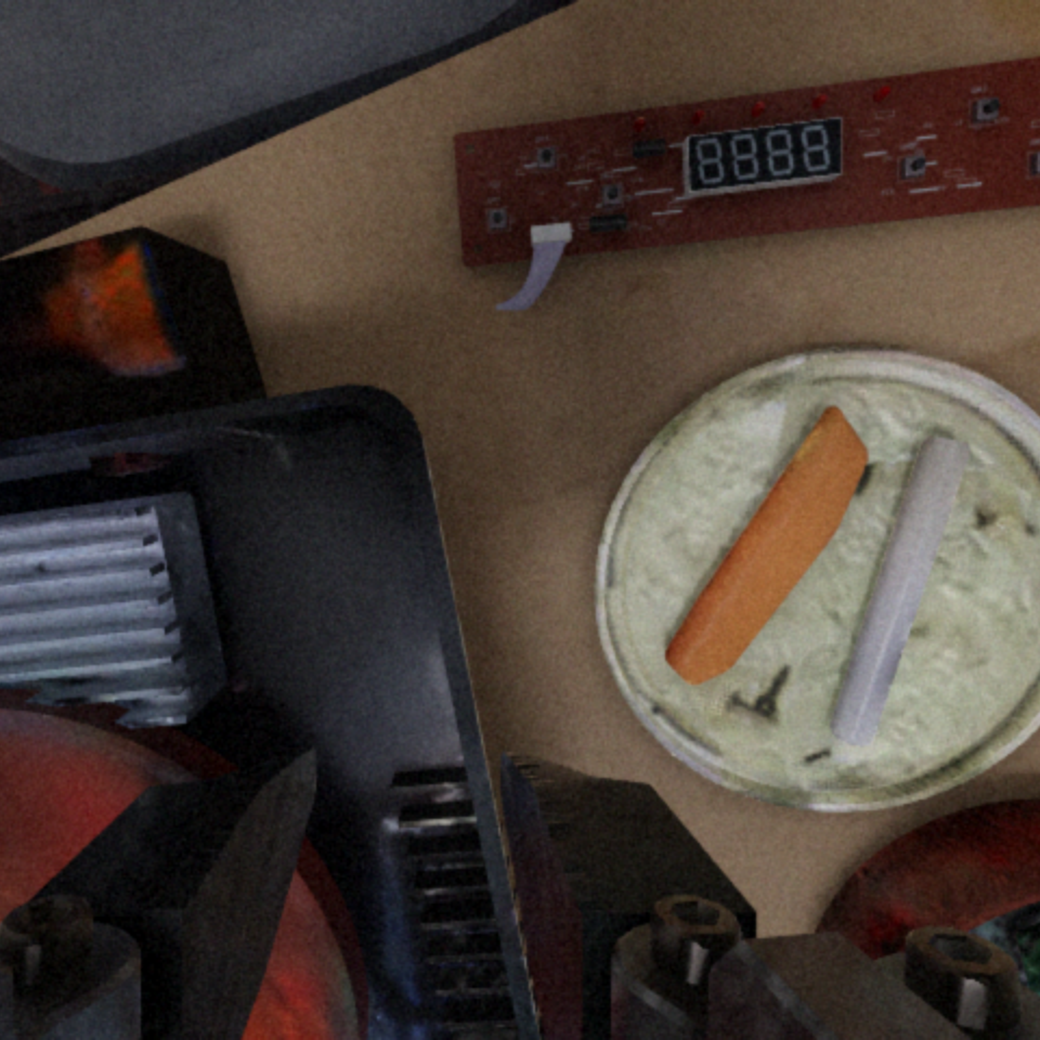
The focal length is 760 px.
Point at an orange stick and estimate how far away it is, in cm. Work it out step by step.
Location: (763, 544)
Endpoints: (686, 682), (855, 433)
Size in the image = √((855 - 686)² + (682 - 433)²) = 301 px
Physical size ≈ 9.1 cm
Depth = focal length · physical size / size in the image = 760 · 9.1 / 301 = 23.0 cm
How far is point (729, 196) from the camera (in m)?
0.229
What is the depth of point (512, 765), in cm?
9.9
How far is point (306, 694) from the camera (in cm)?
20.1
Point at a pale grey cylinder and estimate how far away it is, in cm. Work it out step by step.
Location: (917, 547)
Endpoints: (847, 742), (948, 439)
Size in the image = √((948 - 847)² + (742 - 439)²) = 319 px
Physical size ≈ 9.9 cm
Depth = focal length · physical size / size in the image = 760 · 9.9 / 319 = 23.6 cm
